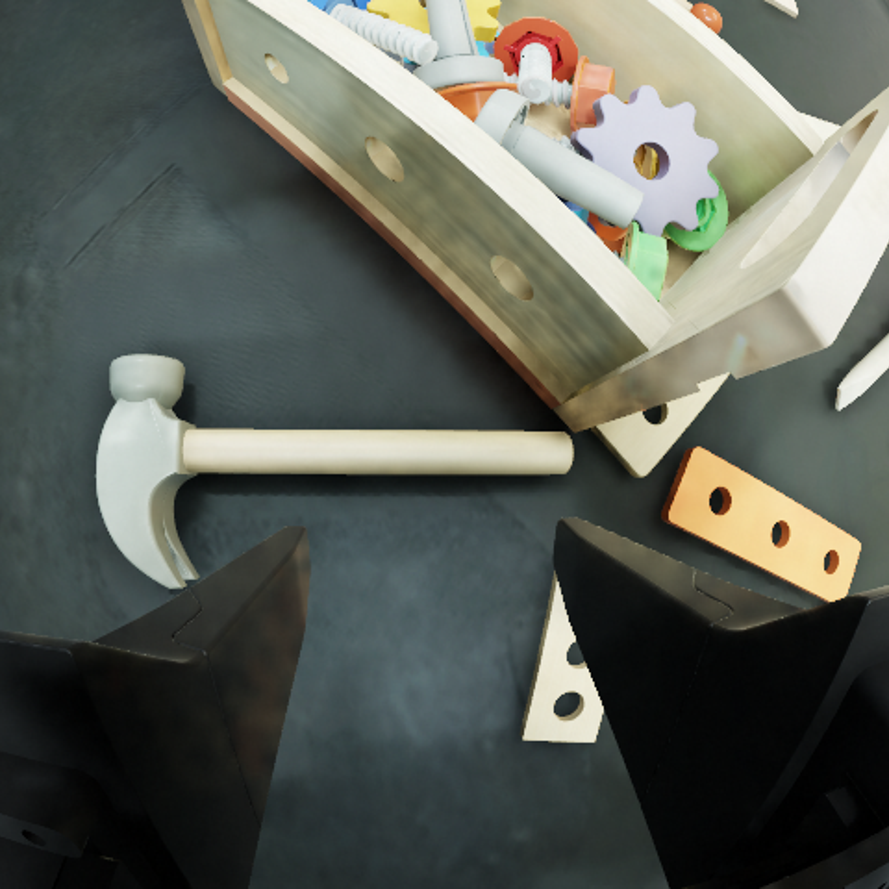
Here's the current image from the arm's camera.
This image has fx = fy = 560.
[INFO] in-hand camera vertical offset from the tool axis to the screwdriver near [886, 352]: Up by 3 cm
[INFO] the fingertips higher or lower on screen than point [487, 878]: Higher
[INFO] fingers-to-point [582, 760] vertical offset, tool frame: Down by 12 cm
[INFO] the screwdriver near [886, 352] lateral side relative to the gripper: Right
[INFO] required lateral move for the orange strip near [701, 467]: Right
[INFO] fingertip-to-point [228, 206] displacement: Left by 7 cm; up by 8 cm; forward by 12 cm
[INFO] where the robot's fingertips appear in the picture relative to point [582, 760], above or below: Above
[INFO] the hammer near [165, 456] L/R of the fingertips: Left
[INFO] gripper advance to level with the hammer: 6 cm
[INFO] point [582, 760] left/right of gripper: Right
